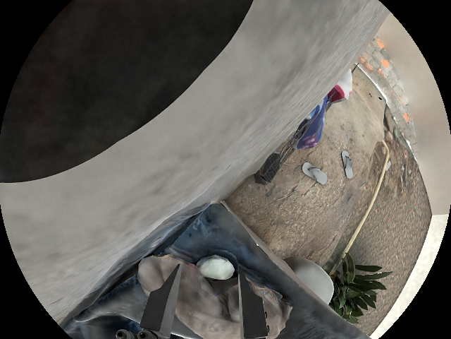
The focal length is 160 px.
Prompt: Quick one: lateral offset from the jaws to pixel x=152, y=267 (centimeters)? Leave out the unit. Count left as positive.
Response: +5.7

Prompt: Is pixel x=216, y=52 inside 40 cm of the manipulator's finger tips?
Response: Yep

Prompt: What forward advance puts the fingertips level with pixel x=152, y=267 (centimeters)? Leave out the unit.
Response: 0.7

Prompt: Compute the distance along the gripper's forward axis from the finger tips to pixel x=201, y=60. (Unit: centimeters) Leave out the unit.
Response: 7.2

